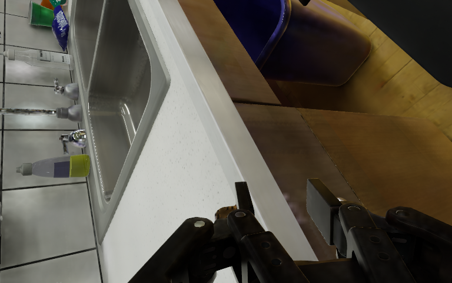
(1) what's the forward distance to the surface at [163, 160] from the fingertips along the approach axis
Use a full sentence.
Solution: The forward distance from the fingertips along the gripper's axis to the surface at [163, 160] is 20.7cm.
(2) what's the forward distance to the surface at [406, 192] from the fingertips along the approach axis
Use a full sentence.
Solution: The forward distance from the fingertips along the gripper's axis to the surface at [406, 192] is 23.9cm.
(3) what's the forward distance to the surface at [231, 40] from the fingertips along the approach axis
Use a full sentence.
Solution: The forward distance from the fingertips along the gripper's axis to the surface at [231, 40] is 36.1cm.
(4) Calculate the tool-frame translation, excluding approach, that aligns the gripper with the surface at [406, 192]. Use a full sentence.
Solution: In the end effector's frame, pointing the fingers straight at the surface at [406, 192] calls for a shift of 25.9cm right and 11.1cm down.
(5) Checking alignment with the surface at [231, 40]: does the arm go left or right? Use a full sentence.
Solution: Aligning the TCP with the surface at [231, 40] requires a shift to the left.
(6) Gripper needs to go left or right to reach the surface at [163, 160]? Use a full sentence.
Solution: The surface at [163, 160] is positioned to the gripper's left.
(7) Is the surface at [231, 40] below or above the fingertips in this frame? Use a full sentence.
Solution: In the frame, the surface at [231, 40] is above the fingertips.
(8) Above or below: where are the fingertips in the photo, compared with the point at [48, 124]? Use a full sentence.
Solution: In the photo, the fingertips are below the point at [48, 124].
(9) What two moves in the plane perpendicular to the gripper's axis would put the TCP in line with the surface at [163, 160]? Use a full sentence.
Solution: The in-plane displacement from the gripper axis to the surface at [163, 160] amounts to 11.1cm left and 4.4cm down.
